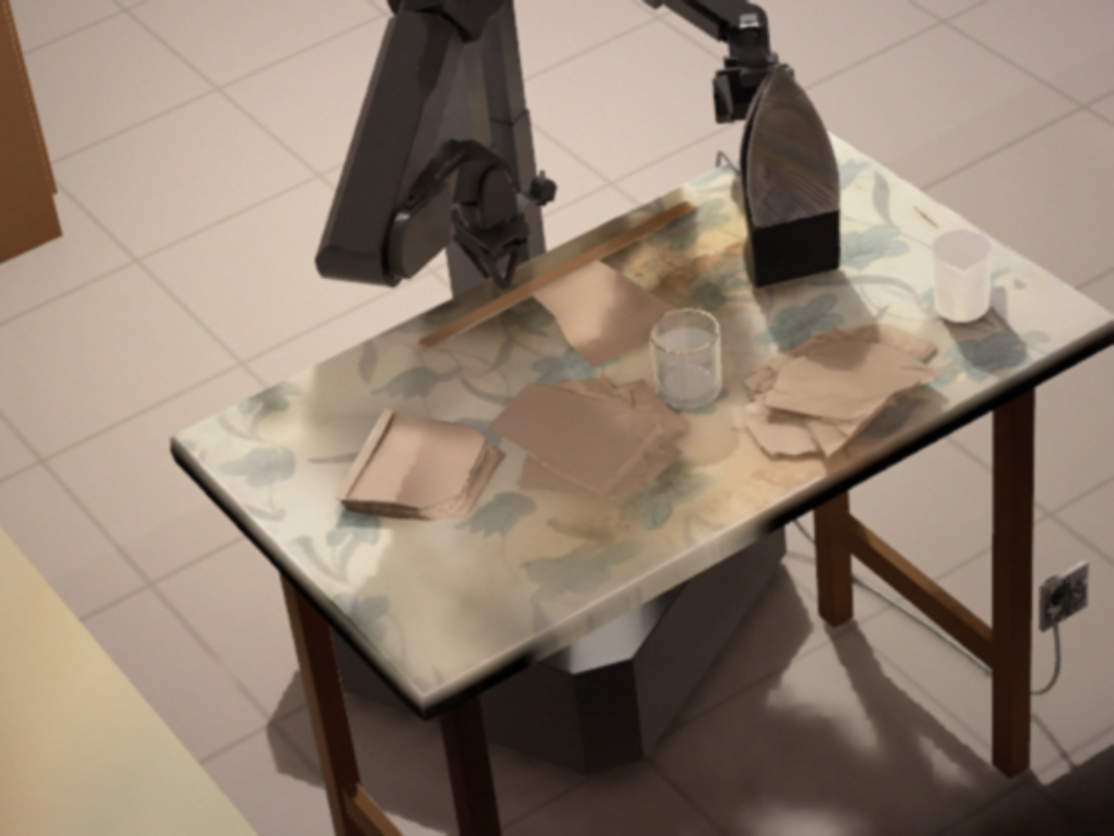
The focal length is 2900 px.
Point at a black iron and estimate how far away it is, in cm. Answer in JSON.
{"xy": [796, 248], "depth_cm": 377.0}
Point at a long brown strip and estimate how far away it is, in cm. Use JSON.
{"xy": [587, 258], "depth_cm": 388.8}
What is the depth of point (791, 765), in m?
4.233
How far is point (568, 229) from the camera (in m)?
5.302
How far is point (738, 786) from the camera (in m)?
4.214
